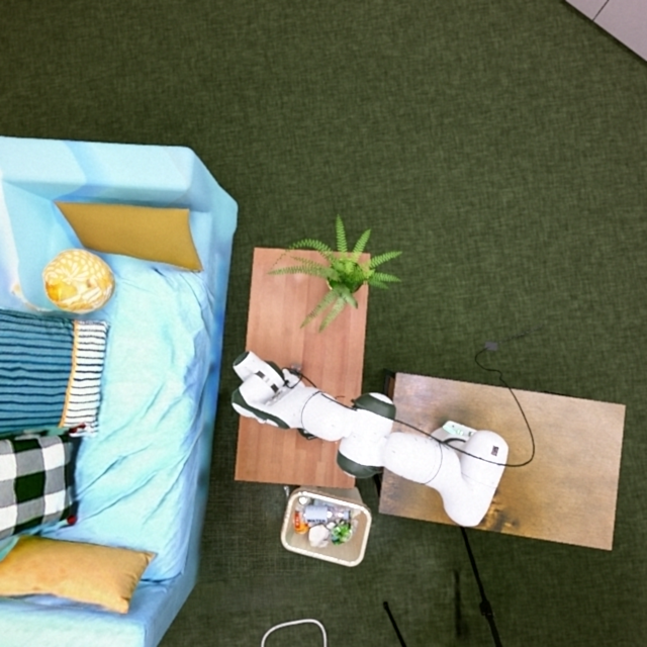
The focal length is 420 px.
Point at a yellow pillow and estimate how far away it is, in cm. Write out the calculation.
Pixel: (63, 564)
Endpoints: (71, 606), (79, 541)
Size in the image = sqrt((79 - 71)^2 + (606 - 541)^2) = 65 px
Actual size ≈ 23.0 cm
Depth = focal length * actual size / size in the image = 420 * 23.0 / 65 = 148.6 cm
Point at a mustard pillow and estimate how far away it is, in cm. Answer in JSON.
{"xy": [169, 230], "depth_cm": 155.9}
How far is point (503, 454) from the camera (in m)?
1.099
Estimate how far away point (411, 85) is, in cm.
215.3
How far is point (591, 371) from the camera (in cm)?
201.9
